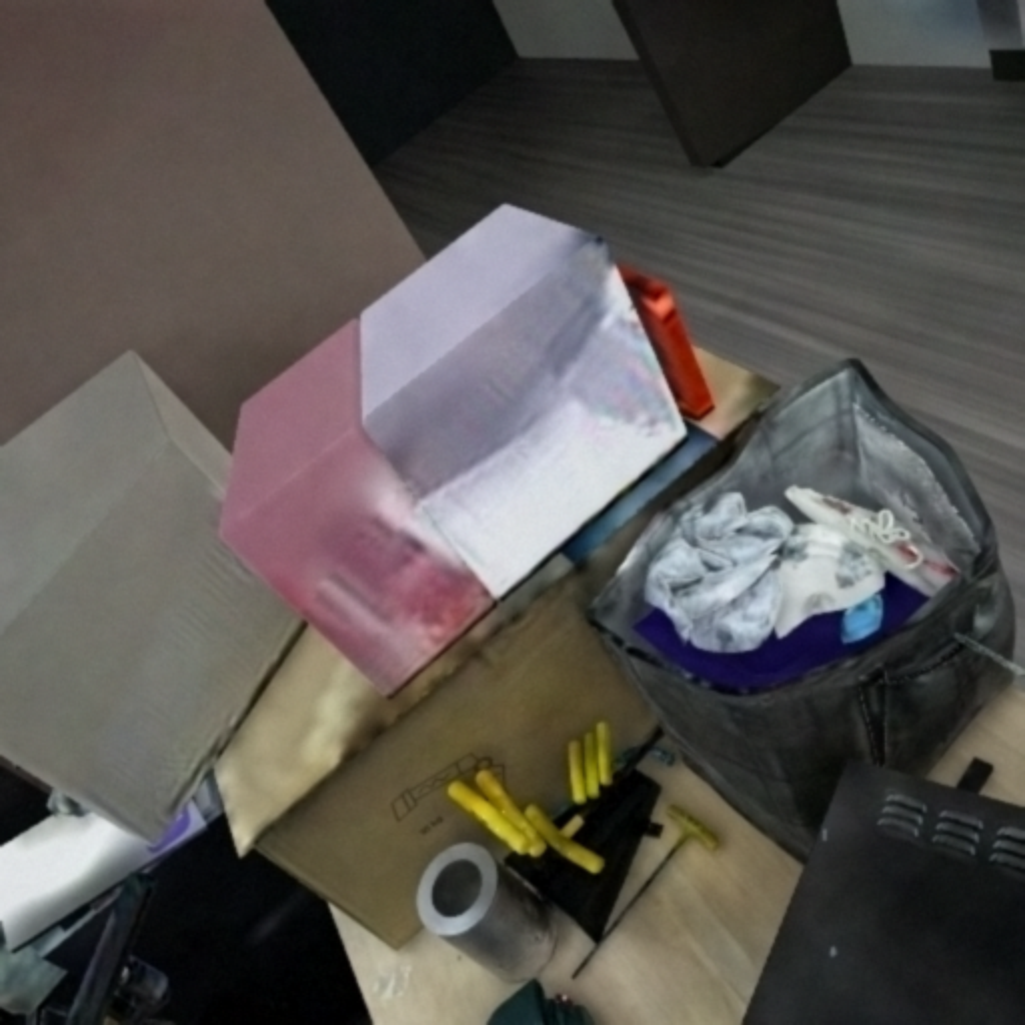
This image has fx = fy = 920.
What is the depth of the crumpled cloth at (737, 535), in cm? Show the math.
Actual size ≈ 14.7 cm
Edges: (714, 495), (780, 609)
Apparent size = √((780 − 714)² + (609 − 495)²) = 132 px
Depth = focal length × actual size / apparent size = 920 × 14.7 / 132 = 102.5 cm
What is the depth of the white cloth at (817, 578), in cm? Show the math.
Actual size ≈ 6.0 cm
Edges: (808, 558), (831, 610)
Apparent size = √((831 − 808)² + (610 − 558)²) = 57 px
Depth = focal length × actual size / apparent size = 920 × 6.0 / 57 = 96.8 cm
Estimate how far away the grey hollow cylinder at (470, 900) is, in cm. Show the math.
Actual size ≈ 18.1 cm
Edges: (428, 865), (546, 965)
Apparent size = √((546 − 428)² + (965 − 865)²) = 155 px
Depth = focal length × actual size / apparent size = 920 × 18.1 / 155 = 107.4 cm
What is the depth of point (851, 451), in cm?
109.1
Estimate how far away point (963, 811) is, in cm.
69.0
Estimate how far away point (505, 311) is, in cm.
83.8
